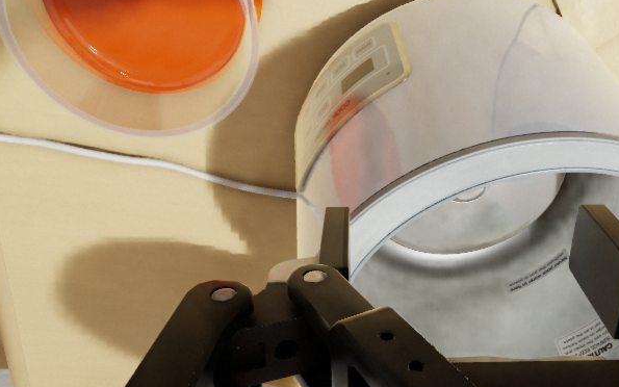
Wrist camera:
Is the separation between the clear bowl at x=146, y=9 and the camera under 600 mm?
=> yes
What's the length of the vector from the clear bowl at x=146, y=9 to the spot at x=316, y=208?
=> 196 mm
Find the distance between the spot at x=33, y=279 and the camera.
=> 600 mm
Determine whether the spot at x=422, y=231 or the spot at x=364, y=118 is closer to the camera.
=> the spot at x=364, y=118
